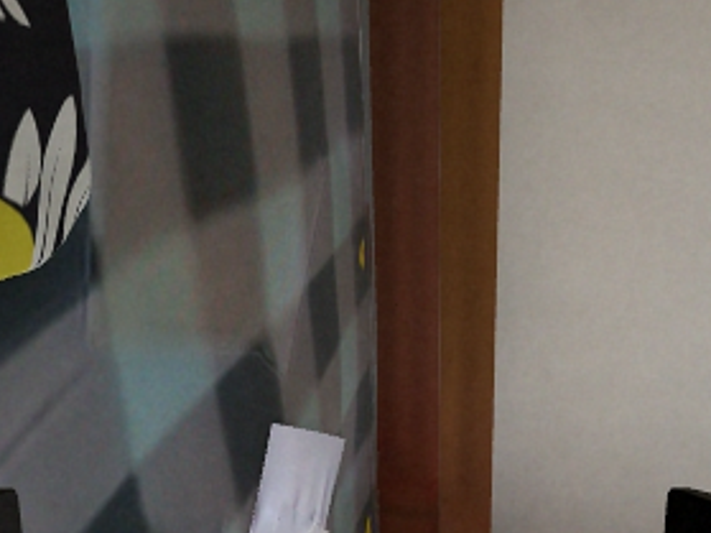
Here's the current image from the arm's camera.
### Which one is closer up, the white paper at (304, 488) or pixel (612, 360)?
the white paper at (304, 488)

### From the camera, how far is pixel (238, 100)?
519 mm

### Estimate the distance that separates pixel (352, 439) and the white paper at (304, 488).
294 mm

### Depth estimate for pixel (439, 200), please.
1094 mm

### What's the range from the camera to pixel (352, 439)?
977 mm

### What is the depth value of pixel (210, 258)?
489 mm

